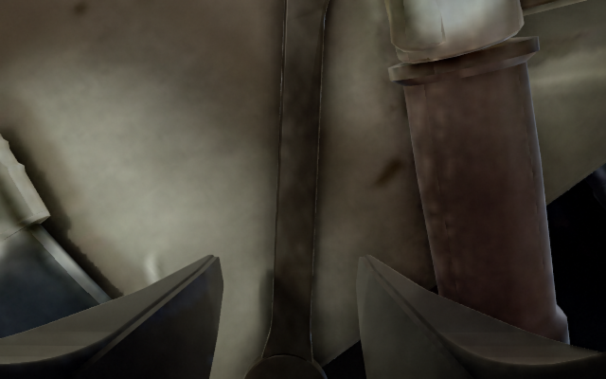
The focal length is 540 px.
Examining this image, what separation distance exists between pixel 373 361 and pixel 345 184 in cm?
6.4

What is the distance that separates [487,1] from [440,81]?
0.065 ft

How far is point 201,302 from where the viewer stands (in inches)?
4.11

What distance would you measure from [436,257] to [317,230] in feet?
0.12

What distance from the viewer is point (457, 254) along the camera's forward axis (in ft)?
0.43

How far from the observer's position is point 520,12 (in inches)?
4.51

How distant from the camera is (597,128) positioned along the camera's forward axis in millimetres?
157

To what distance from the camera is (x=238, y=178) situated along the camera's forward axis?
15.9 centimetres

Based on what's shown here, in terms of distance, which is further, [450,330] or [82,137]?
[82,137]

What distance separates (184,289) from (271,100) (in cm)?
7.9

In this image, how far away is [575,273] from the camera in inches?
28.78

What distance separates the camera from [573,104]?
157 mm

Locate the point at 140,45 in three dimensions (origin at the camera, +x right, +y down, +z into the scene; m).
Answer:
(-0.047, -0.041, 0.156)

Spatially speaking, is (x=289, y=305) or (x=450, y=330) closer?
(x=450, y=330)

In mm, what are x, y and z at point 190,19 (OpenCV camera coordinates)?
(-32, -49, 155)

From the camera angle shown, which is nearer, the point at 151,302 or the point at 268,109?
the point at 151,302

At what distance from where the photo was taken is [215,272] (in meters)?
0.12
